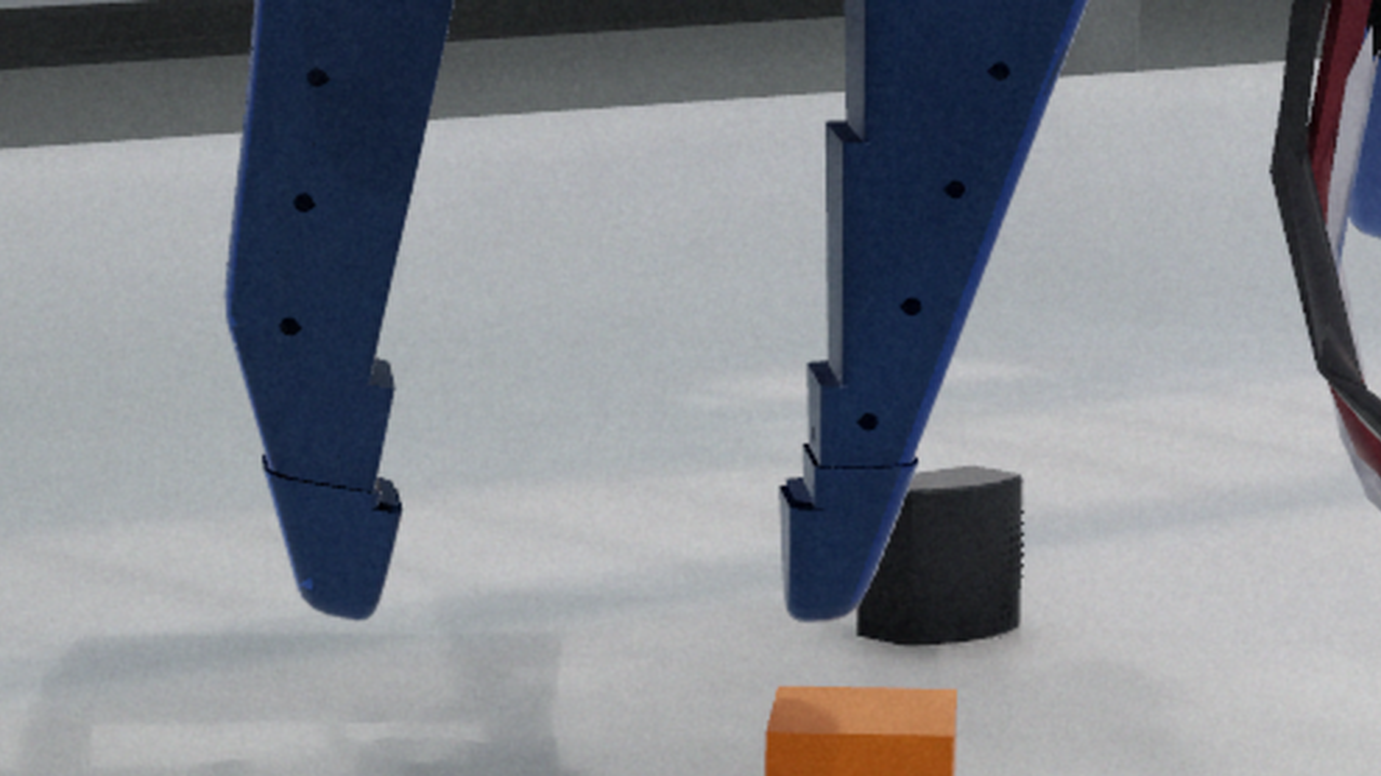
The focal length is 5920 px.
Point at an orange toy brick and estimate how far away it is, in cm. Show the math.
Location: (838, 757)
Endpoints: (764, 764), (956, 764)
Size in the image = 956 - 764 = 192 px
Actual size ≈ 1.6 cm
Depth = focal length × actual size / size in the image = 5920 × 1.6 / 192 = 49.3 cm
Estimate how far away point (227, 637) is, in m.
0.593
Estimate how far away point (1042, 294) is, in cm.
85.9
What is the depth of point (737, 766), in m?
0.537
